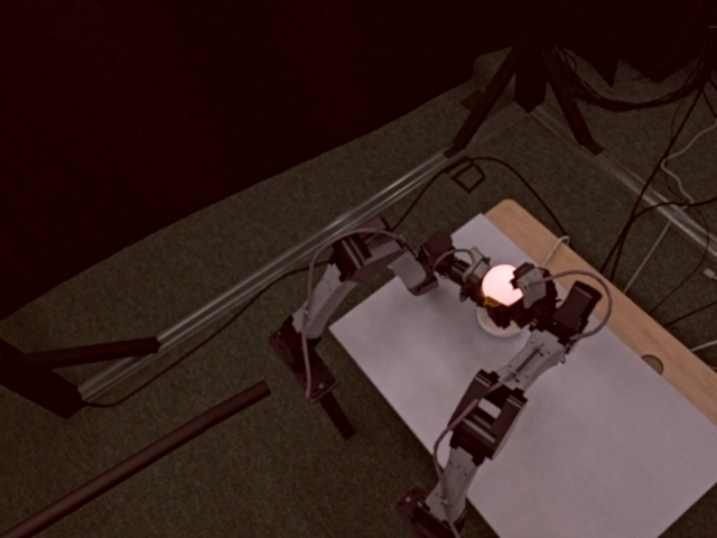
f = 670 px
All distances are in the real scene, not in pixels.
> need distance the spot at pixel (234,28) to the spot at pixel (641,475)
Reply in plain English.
roughly 1.70 m
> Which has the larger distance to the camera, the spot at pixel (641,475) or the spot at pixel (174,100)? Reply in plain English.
Looks like the spot at pixel (174,100).
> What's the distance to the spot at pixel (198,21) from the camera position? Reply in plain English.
That's 2.03 m.
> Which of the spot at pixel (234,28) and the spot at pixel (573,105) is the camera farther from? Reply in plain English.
I think the spot at pixel (573,105).
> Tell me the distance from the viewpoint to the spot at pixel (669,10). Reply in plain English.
Its depth is about 2.35 m.
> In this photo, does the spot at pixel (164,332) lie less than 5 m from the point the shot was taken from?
Yes
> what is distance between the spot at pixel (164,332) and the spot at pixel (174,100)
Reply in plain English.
Roughly 0.81 m.
